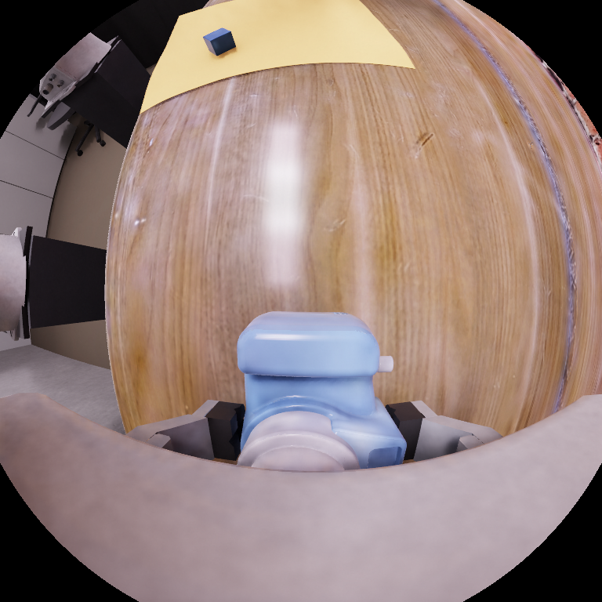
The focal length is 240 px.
The blue block lies roughly 34.8 centimetres from the fingertips.
